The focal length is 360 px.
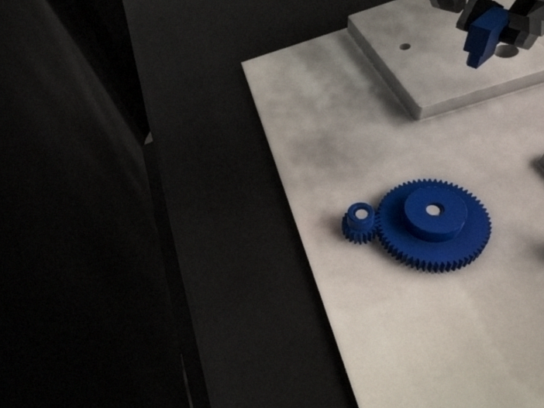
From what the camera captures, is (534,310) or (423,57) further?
(423,57)

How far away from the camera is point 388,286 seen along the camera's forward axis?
0.22m

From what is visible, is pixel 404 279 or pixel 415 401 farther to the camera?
pixel 404 279

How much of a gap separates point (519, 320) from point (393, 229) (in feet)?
0.25

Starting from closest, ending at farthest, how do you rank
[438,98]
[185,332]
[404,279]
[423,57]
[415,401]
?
[415,401] → [404,279] → [438,98] → [423,57] → [185,332]

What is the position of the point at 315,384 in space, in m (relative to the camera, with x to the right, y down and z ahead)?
(0.023, 0.098, 0.196)

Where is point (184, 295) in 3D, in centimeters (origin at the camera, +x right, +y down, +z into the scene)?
(-28.0, 28.9, 111.4)

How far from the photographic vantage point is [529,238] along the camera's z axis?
0.723 ft

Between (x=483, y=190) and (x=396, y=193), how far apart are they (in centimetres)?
5.5

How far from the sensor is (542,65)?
0.28 meters

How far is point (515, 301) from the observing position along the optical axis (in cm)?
20.1

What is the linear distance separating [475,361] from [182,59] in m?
0.39

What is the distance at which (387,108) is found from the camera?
0.993ft

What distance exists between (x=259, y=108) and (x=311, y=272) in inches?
6.55

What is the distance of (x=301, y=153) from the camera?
29.0 cm

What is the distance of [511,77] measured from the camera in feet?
0.92

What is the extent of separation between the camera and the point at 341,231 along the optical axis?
24.2 centimetres
